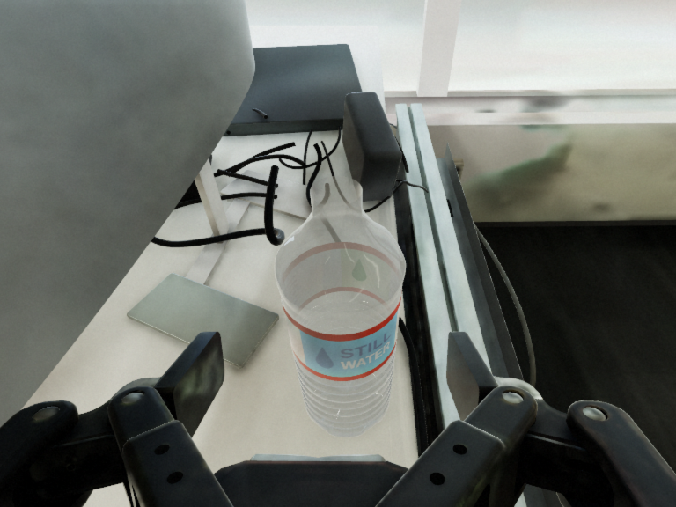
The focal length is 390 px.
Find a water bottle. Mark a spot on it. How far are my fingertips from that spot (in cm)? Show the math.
Where the fingertips would meet: pixel (336, 336), depth: about 16.2 cm
Water bottle: pixel (356, 279), depth: about 17.3 cm
Forward = object depth - fingertip depth = 17.3 - 16.2 = 1.1 cm
Right of the fingertips: about 0.8 cm
Down from the fingertips: about -2.3 cm
Distance = sqrt(forward^2 + right^2 + down^2) = sqrt(1.1^2 + 0.8^2 + (-2.3)^2) = 2.7 cm
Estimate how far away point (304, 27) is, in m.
1.029
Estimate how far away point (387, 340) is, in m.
0.209
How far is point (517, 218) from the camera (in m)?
1.604
